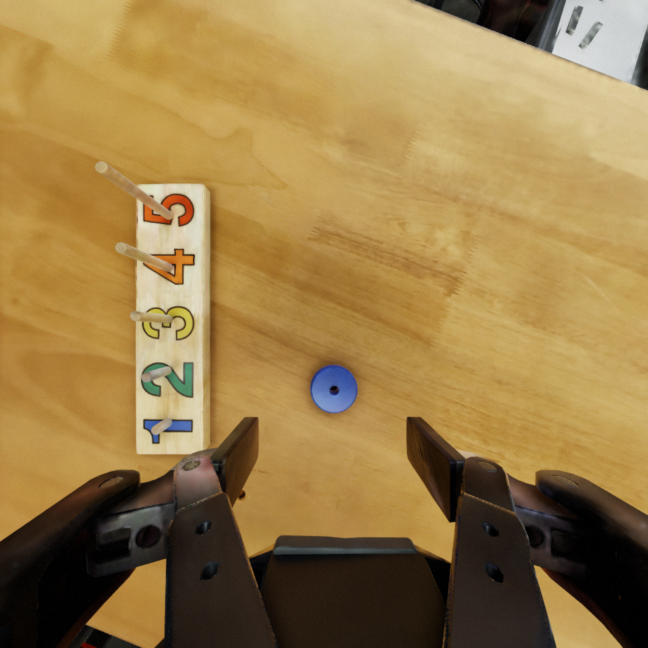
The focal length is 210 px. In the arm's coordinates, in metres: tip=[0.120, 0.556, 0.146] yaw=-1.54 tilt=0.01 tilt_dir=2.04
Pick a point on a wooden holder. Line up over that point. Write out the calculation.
Wooden holder: pixel (181, 331)
Where the gripper would land: (330, 397)
Gap right in the image ≈ -0.118 m
Gap up in the image ≈ 0.053 m
Image right, in the arm's axes = (cos(yaw), sin(yaw)) = (cos(-1.54), sin(-1.54)) = (0.031, -1.000)
Image up, in the arm's axes = (-sin(yaw), cos(yaw)) = (1.000, 0.031)
Move = gap right · image right + gap up · image up = -0.118 · (0.031, -1.000) + 0.053 · (1.000, 0.031) = (0.049, 0.120) m
Goal = tip + move = (0.120, 0.556) + (0.049, 0.120) = (0.169, 0.676) m
Length of the move = √(0.049² + 0.120²) = 0.130 m
Lined up before moving (within 0.02 m)? 0.130 ≥ 0.02, so no
